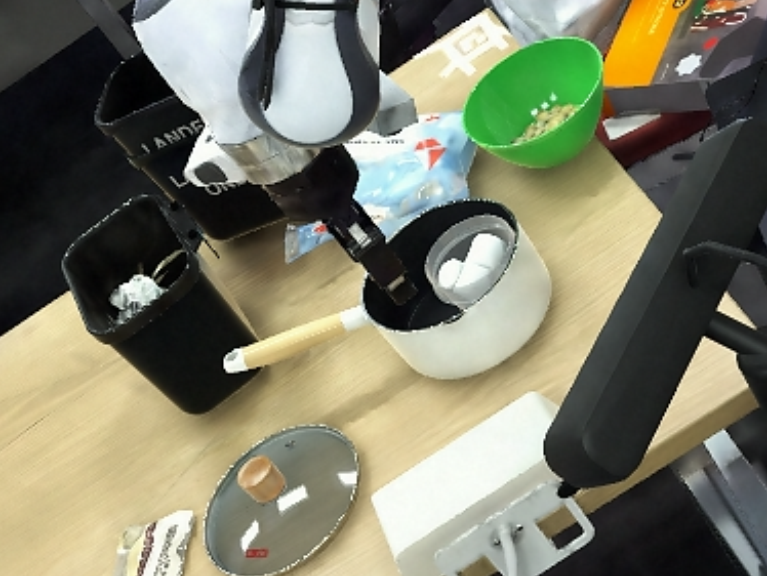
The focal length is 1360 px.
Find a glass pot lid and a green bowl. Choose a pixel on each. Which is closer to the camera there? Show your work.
Glass pot lid: pixel (277, 511), depth: about 124.0 cm
Green bowl: pixel (493, 115), depth: about 144.8 cm
Depths: 124.0 < 144.8
Answer: glass pot lid
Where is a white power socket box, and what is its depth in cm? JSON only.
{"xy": [487, 480], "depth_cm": 110.0}
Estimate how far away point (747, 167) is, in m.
0.56
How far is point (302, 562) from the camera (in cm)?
120.8
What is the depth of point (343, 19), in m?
0.90
